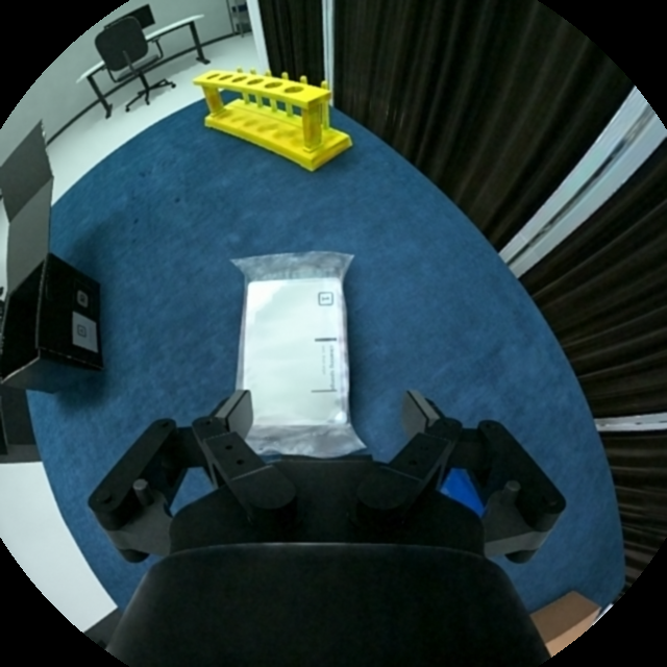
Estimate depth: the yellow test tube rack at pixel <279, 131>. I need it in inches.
~10.4 in.
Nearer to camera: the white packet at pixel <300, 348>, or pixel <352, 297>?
The white packet at pixel <300, 348>.
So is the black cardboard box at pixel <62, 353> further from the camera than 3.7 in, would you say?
Yep.
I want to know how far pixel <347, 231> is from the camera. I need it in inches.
~9.4 in.
